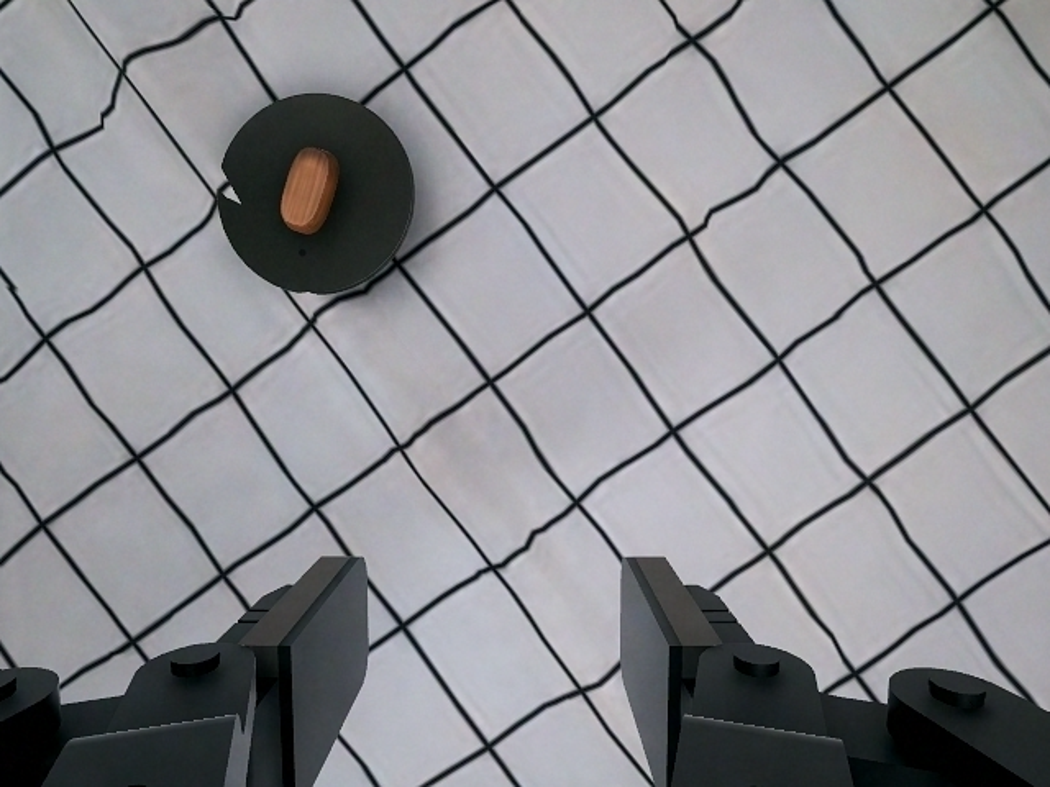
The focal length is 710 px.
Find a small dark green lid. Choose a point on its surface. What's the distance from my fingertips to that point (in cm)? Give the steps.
Where the fingertips would meet: pixel (492, 623), depth ≈ 11.7 cm
Small dark green lid: pixel (337, 189), depth ≈ 21.1 cm
Ahead = object depth - fingertip depth = 21.1 - 11.7 = 9.4 cm
Right of the fingertips ≈ -5.1 cm
Down from the fingertips ≈ -9.9 cm
Straight-line distance = √(ahead² + right² + down²) = √(9.4² + (-5.1)² + (-9.9)²) = 14.6 cm
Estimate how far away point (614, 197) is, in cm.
22.1
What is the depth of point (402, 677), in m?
0.229
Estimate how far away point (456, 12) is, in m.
0.221
